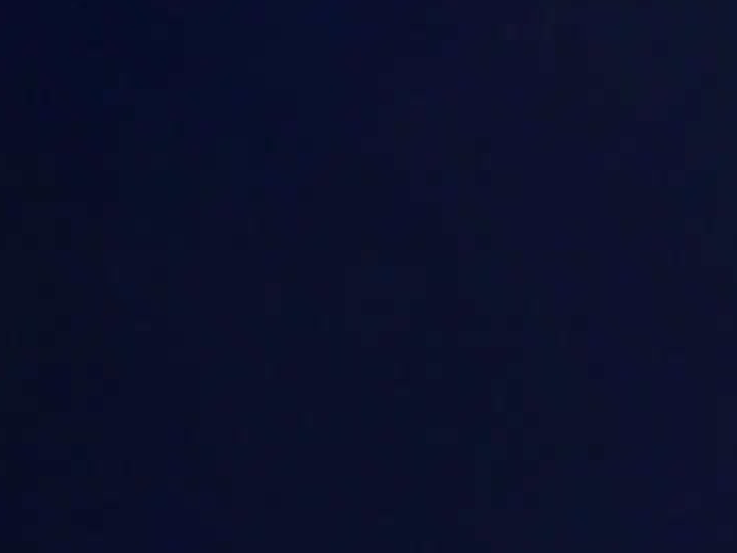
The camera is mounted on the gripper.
Quick one: depth of the surface at column 600, row 59 (inches)?
=> 6.1
Tell me the distance from the camera to the surface at column 707, row 158. Report lengths in inches.
=> 6.0
Check whether the distance from the camera to the surface at column 630, row 459 is below 3 inches.
=> no
From the surface at column 630, row 459, how far is the surface at column 49, row 101 (inches)?
=> 2.2
What's the depth to the surface at column 168, row 545 (inches)?
=> 5.6
Please report the distance between the lens and the surface at column 49, row 101. Report lengths in inches.
=> 6.1
I want to know how far the surface at column 31, row 432 is from the camera. Report lengths in inches.
=> 5.7
